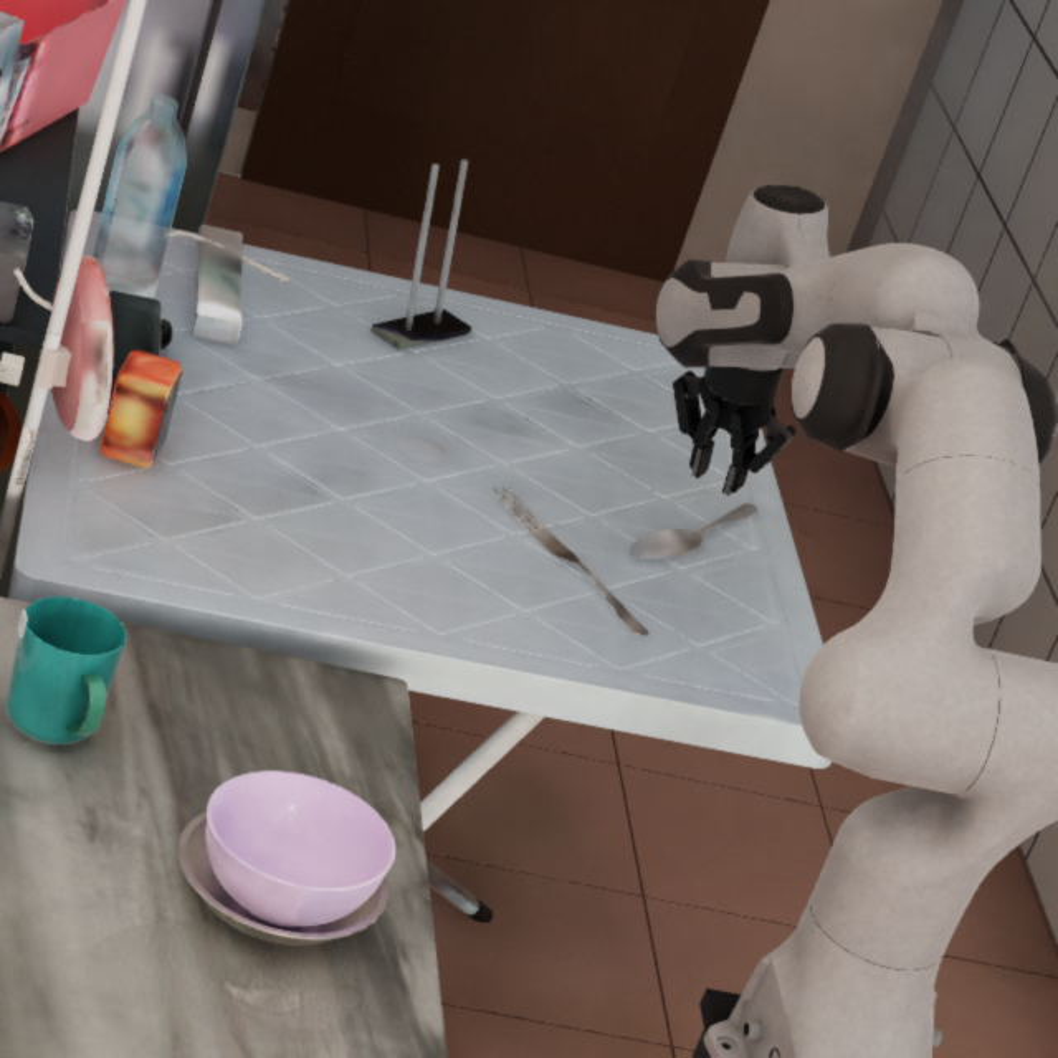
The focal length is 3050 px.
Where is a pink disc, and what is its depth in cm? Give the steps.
Pixel: (78, 407)
Edge pixels: (67, 431), (96, 259)
Size in pixels = √((96 − 67)² + (431 − 259)²) = 174 px
True size ≈ 16.2 cm
Distance from the camera = focal length × true size ÷ size in pixels = 3050 × 16.2 ÷ 174 = 284.0 cm
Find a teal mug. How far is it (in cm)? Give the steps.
Pixel: (68, 701)
Edge pixels: (38, 740), (81, 600)
Size in pixels = √((81 − 38)² + (740 − 600)²) = 146 px
True size ≈ 12.1 cm
Distance from the camera = focal length × true size ÷ size in pixels = 3050 × 12.1 ÷ 146 = 252.8 cm
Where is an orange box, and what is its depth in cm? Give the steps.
Pixel: (133, 395)
Edge pixels: (128, 462), (154, 354)
Size in pixels = √((154 − 128)² + (462 − 354)²) = 111 px
True size ≈ 10.8 cm
Distance from the camera = focal length × true size ÷ size in pixels = 3050 × 10.8 ÷ 111 = 296.8 cm
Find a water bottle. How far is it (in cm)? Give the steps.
Pixel: (136, 237)
Edge pixels: (109, 186), (176, 203)
Size in pixels = √((176 − 109)² + (203 − 186)²) = 69 px
True size ≈ 7.2 cm
Distance from the camera = focal length × true size ÷ size in pixels = 3050 × 7.2 ÷ 69 = 318.3 cm
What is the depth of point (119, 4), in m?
3.355
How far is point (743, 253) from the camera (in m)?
2.874
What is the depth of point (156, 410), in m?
2.902
